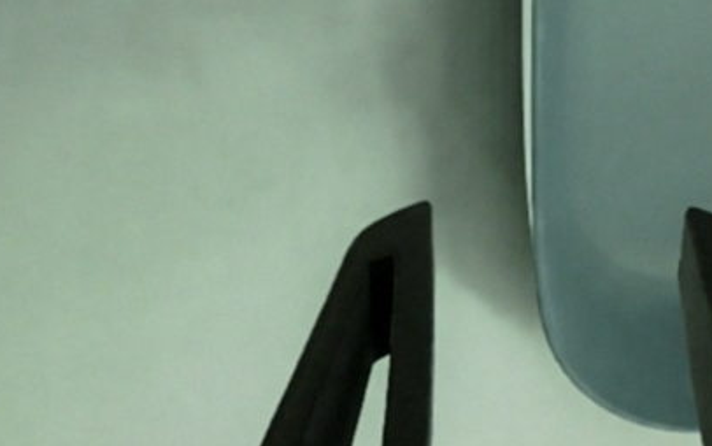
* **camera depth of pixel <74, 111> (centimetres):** 14.6
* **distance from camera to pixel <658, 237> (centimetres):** 18.7
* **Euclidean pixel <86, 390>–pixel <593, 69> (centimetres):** 8.1
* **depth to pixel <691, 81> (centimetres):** 17.2
